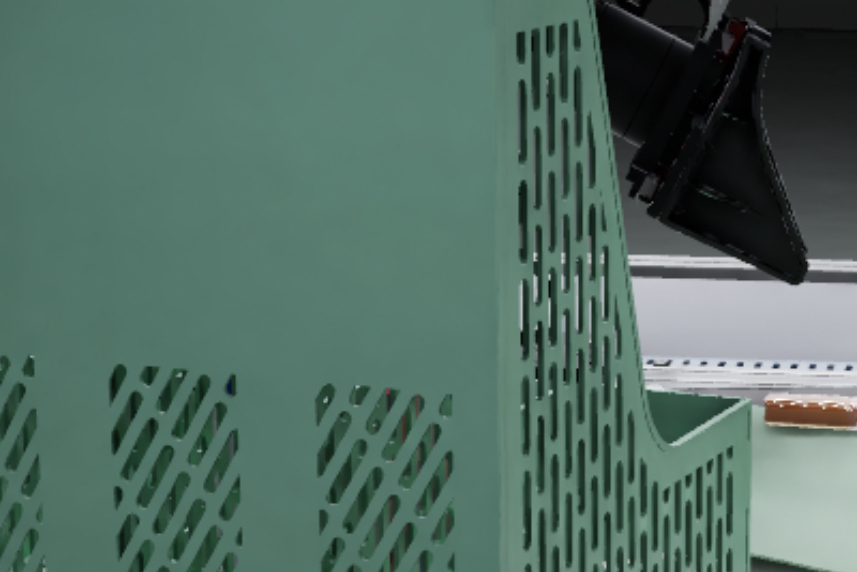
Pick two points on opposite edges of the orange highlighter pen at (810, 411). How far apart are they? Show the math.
Actual size ≈ 4.3 cm
Opposite edges: (764, 411), (848, 411)
Size in the image = 848 - 764 = 84 px
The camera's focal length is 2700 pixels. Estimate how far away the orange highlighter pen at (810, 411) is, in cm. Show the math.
Depth = focal length × actual size / size in the image = 2700 × 4.3 / 84 = 138.2 cm
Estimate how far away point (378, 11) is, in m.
0.858
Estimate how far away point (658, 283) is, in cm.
197.1
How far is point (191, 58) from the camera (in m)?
0.887
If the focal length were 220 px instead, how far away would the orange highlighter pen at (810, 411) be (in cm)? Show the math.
Depth = focal length × actual size / size in the image = 220 × 4.3 / 84 = 11.3 cm
